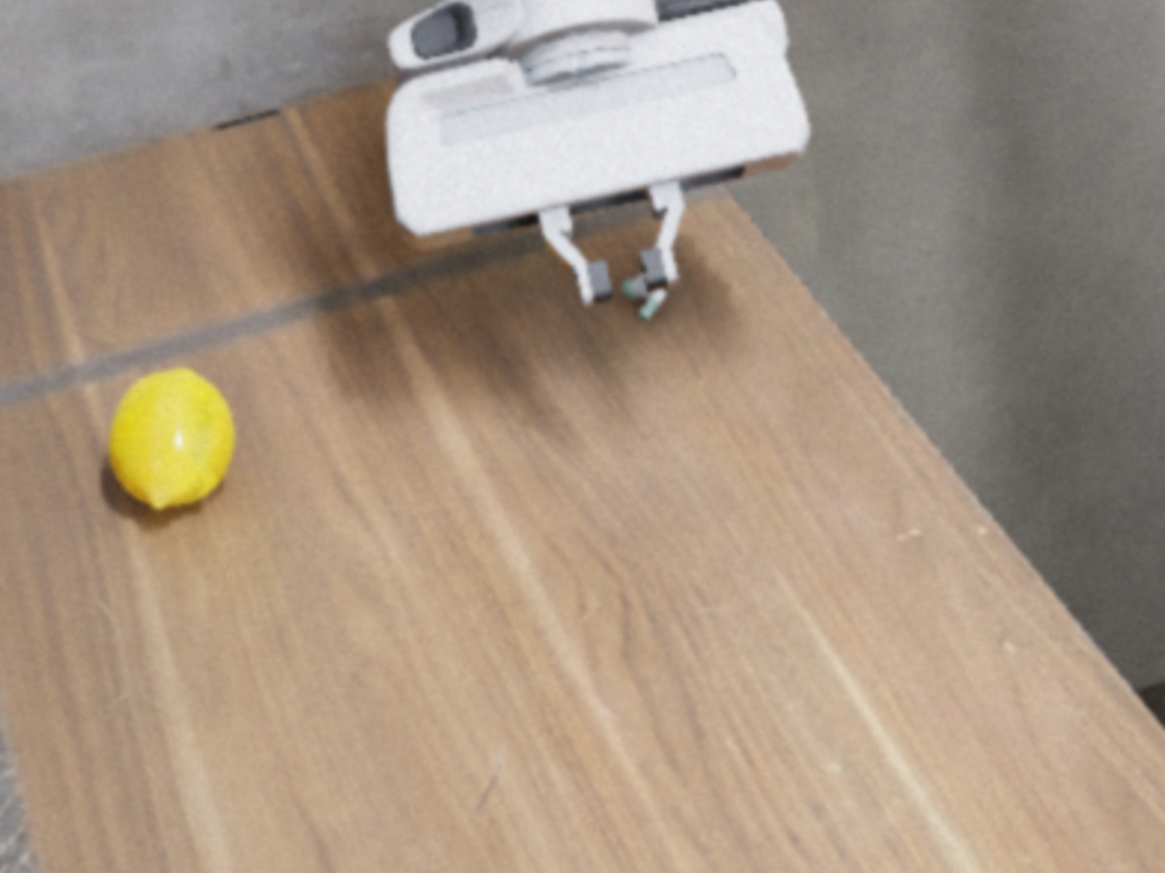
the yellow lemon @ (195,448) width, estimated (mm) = 64
